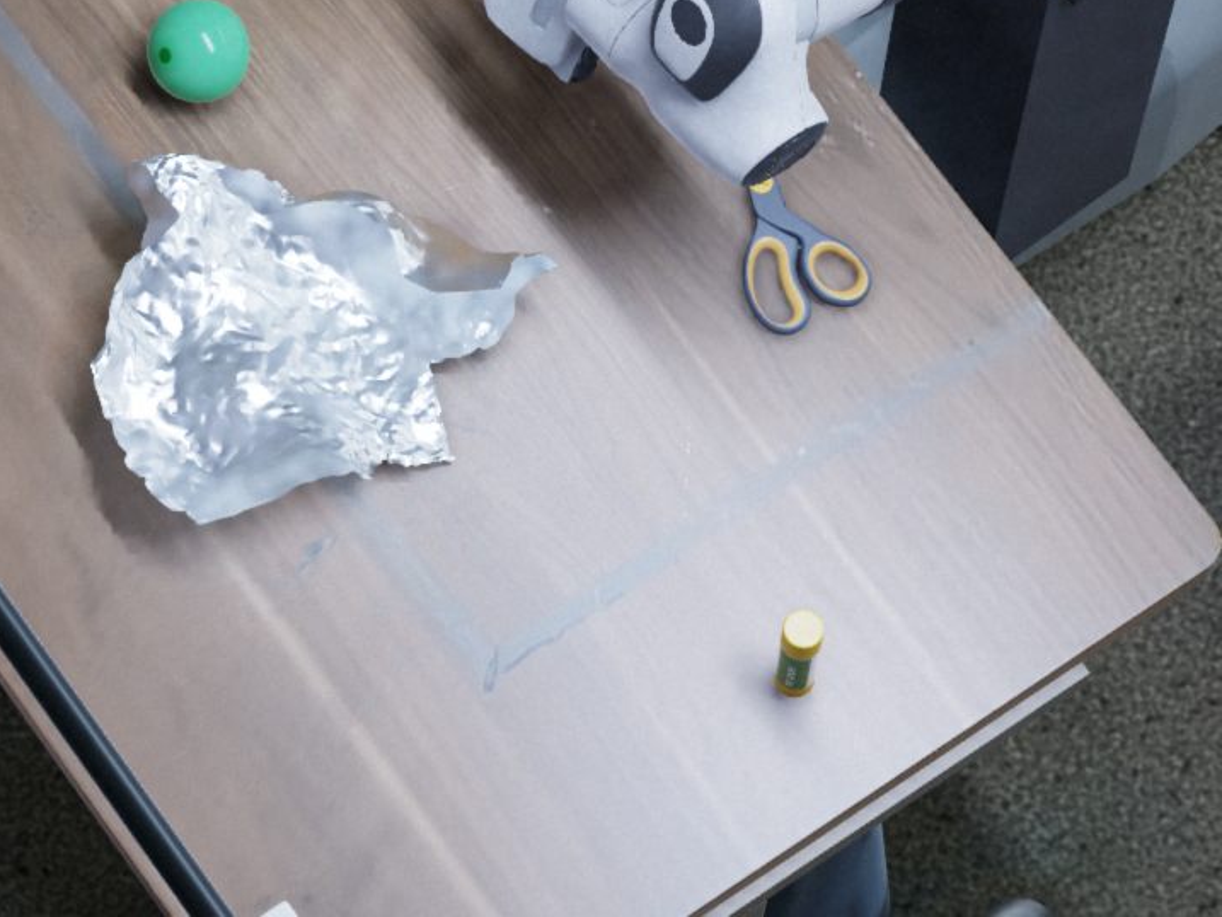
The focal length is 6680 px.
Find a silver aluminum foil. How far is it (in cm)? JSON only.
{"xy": [280, 334], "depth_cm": 449.3}
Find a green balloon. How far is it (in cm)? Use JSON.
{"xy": [213, 41], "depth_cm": 452.4}
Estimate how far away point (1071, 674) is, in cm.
445.5
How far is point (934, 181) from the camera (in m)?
4.558
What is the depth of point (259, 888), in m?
4.377
